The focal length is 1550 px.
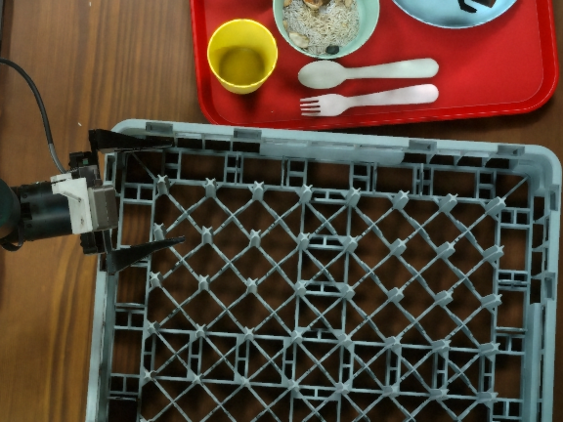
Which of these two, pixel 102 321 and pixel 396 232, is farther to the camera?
pixel 396 232

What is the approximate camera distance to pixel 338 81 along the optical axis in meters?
1.770

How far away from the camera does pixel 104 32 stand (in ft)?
5.838

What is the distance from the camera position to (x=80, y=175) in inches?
57.53

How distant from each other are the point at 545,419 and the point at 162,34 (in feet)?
1.998

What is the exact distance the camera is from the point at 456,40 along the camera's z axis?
1.788m

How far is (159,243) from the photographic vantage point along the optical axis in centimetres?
153.3

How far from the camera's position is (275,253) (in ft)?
5.749

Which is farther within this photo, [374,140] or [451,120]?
[451,120]

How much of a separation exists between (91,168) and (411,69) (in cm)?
46.6

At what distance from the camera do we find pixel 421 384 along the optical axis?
5.703 feet

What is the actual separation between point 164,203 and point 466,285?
35.2 cm

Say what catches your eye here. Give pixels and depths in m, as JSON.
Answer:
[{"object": "yellow cup", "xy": [249, 54], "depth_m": 1.773}, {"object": "white spoon", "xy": [417, 68], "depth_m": 1.773}, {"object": "white fork", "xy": [418, 93], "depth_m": 1.772}, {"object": "green bowl", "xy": [369, 20], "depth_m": 1.763}, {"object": "grey dishwasher rack", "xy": [357, 152], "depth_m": 1.708}]

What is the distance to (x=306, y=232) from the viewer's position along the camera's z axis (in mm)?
1757

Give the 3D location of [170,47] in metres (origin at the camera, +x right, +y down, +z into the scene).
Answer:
(-0.127, -0.188, 1.780)

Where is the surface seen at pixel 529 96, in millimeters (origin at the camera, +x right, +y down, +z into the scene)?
(284, -131, 1782)

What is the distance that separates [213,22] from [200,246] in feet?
0.857
